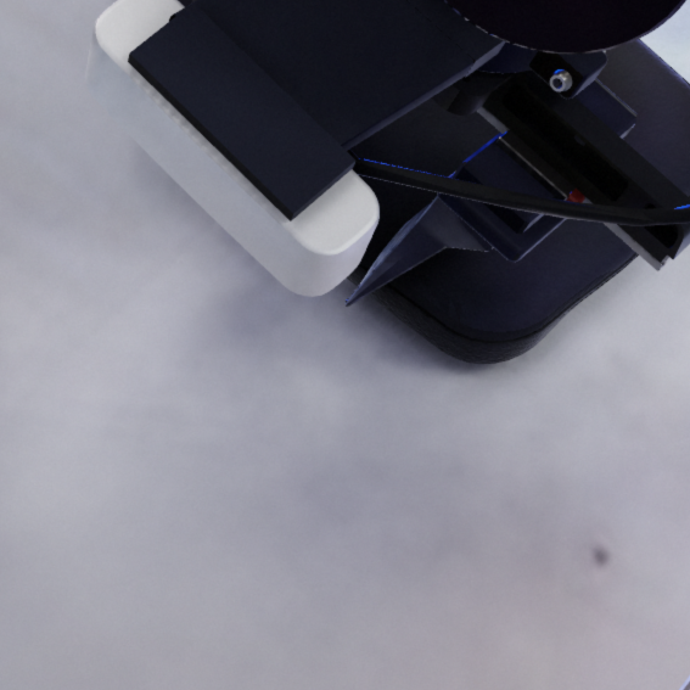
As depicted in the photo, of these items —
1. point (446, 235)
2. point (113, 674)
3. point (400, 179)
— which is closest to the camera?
point (400, 179)

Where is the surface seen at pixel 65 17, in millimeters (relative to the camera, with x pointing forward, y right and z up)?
(713, -82, 96)

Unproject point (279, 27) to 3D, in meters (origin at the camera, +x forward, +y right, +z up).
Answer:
(0.553, -0.015, 0.072)

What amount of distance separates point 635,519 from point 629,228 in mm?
111

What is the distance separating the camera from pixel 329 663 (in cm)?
66.6

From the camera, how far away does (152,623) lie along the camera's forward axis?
668mm

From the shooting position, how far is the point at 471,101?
0.58 meters

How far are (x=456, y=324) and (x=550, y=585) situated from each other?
78mm

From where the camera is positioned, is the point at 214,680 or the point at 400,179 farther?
the point at 214,680

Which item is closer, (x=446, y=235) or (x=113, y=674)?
(x=446, y=235)

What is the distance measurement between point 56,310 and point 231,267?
0.169 ft

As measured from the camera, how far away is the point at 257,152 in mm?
536

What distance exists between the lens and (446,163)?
668mm

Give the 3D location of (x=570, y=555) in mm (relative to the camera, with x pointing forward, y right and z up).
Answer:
(676, 63, -59)

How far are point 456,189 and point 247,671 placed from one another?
0.576ft

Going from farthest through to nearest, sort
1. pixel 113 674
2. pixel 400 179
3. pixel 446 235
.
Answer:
1. pixel 113 674
2. pixel 446 235
3. pixel 400 179

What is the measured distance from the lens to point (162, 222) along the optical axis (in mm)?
698

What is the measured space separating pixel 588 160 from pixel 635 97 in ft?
0.26

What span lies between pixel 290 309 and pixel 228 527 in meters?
0.07

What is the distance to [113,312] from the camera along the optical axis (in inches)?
27.18

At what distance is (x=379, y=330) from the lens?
0.69 meters

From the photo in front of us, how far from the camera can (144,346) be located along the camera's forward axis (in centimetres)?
68.8

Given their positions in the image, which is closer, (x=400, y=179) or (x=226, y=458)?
(x=400, y=179)
